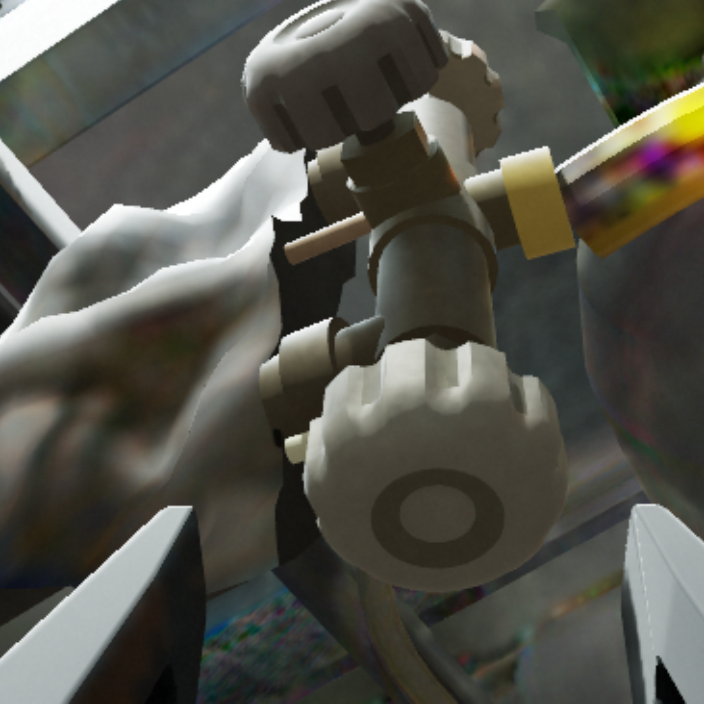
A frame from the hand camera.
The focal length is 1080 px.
<question>What's the lateral misalignment of point [233, 429] relative to the jaws?</question>
<answer>left: 2.3cm</answer>
<question>How far are the fingers' ends from point [191, 464]?</question>
<answer>4.1cm</answer>
<question>Is the target, point [135, 216], left or right of where the fingers are?</question>
<answer>left</answer>
<question>What forward distance along the tool axis separates the fingertips from point [135, 216]?</question>
<answer>10.0cm</answer>
<question>How far does the hand have to reach forward to get level with point [233, 429]?</question>
<answer>2.9cm</answer>
